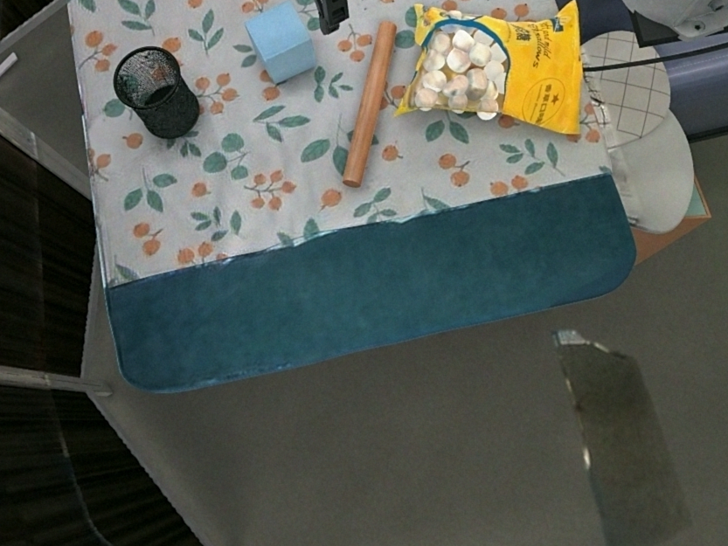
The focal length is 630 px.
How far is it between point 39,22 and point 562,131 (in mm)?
1503

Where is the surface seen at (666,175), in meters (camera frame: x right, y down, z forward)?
(0.525, -0.171, 1.128)

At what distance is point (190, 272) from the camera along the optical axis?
2.757 feet

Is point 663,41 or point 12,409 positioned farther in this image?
point 12,409

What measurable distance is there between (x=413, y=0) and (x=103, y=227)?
0.552 metres

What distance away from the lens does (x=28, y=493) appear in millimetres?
927

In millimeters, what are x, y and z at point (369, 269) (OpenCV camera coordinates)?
(6, -5, 831)

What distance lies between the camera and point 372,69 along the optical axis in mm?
867

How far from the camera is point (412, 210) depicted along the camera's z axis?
845 millimetres

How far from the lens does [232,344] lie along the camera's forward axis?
815 mm

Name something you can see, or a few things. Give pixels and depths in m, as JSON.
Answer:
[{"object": "black mesh pen cup", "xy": [162, 116], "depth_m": 0.825}, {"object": "blue cube", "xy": [273, 34], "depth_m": 0.836}, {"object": "wooden rod", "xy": [350, 180], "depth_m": 0.831}]

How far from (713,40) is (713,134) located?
0.800ft

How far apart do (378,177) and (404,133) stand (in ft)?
0.242

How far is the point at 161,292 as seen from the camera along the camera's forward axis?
0.835m

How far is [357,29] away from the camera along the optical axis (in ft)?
2.990

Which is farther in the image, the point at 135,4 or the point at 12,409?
the point at 12,409

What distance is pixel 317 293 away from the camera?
2.711 ft

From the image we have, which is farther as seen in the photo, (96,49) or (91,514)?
(91,514)
